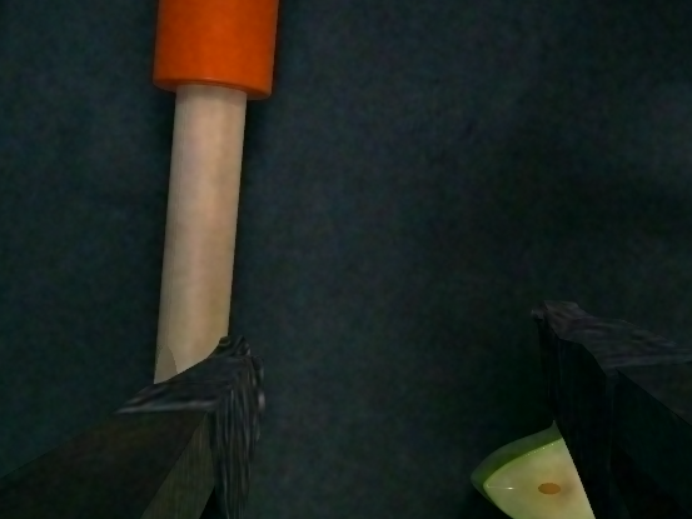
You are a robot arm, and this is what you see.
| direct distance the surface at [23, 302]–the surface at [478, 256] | 8cm |
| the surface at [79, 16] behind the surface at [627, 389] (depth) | 8cm |
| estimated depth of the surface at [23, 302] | 20cm |
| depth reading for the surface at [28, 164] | 20cm |
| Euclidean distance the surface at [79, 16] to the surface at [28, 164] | 3cm |
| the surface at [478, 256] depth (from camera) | 20cm |
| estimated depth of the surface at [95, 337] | 20cm |
